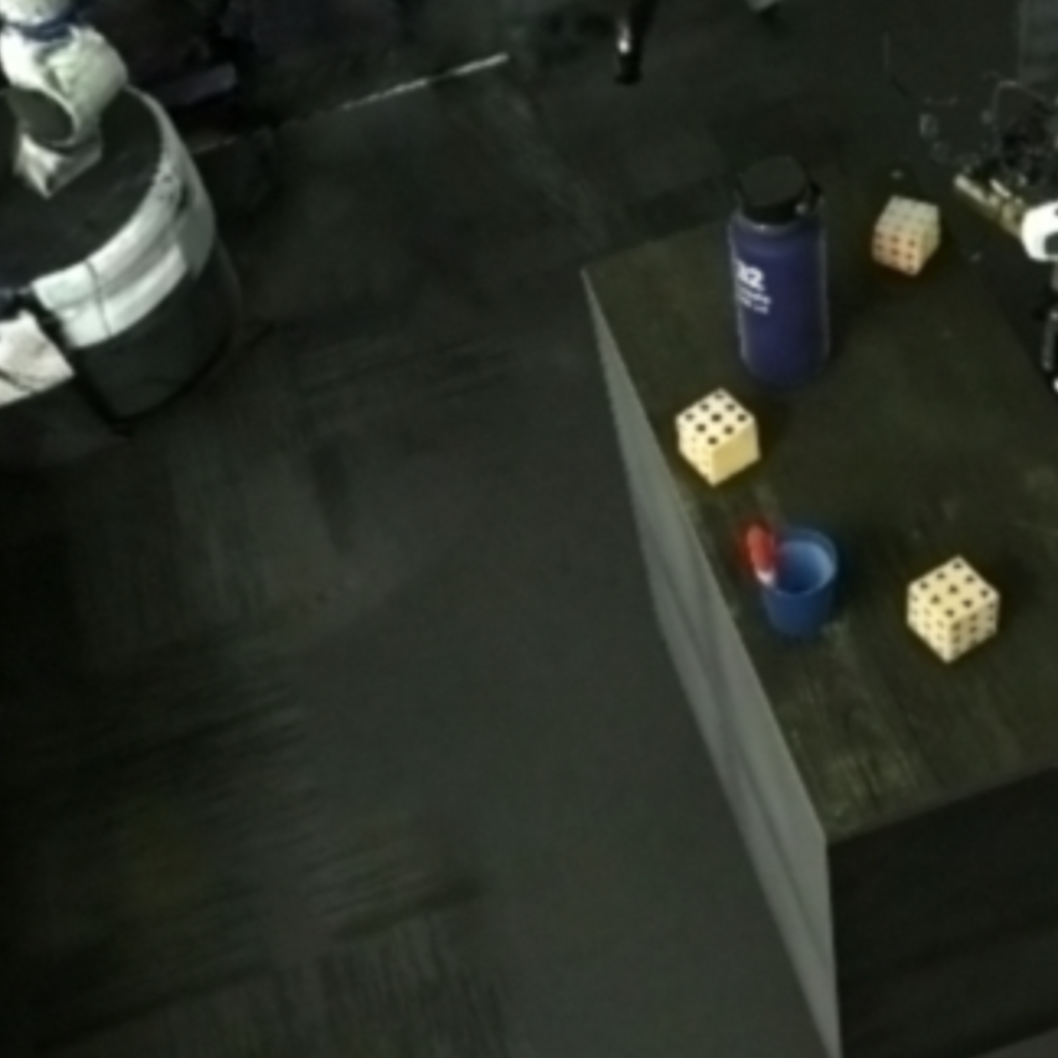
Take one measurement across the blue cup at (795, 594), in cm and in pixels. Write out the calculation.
True size ≈ 9.8 cm
Endpoints: (795, 529), (795, 635)
Apparent size = 635 - 529 = 106 px
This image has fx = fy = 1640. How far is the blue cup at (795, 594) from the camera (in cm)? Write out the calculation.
Depth = focal length × true size / apparent size = 1640 × 9.8 / 106 = 151.6 cm
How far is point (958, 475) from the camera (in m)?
1.61
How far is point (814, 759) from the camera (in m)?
1.47
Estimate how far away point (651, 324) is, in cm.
177.4
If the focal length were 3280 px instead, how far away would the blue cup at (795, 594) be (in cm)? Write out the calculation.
Depth = focal length × true size / apparent size = 3280 × 9.8 / 106 = 303.2 cm
